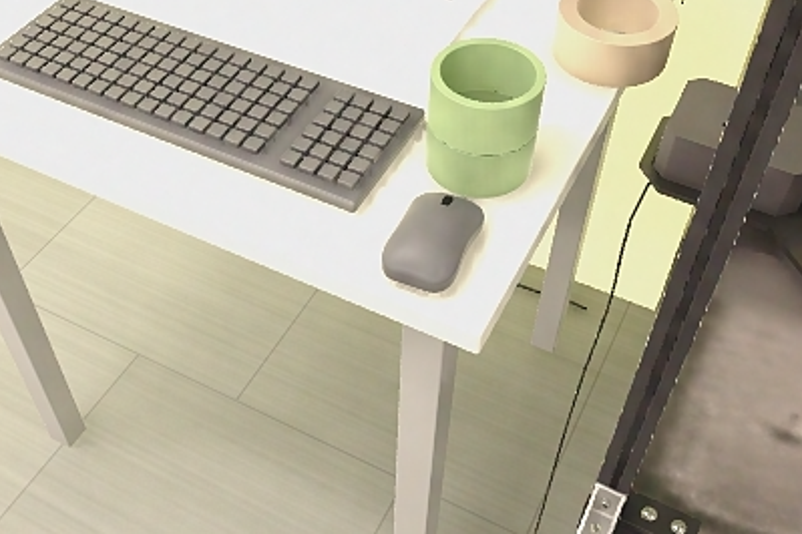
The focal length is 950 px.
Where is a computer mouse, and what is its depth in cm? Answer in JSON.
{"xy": [451, 231], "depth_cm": 74.1}
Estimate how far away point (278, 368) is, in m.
1.580
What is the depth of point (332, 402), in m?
1.534
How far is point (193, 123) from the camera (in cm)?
84.9
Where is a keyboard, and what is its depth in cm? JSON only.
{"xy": [336, 121], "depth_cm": 85.0}
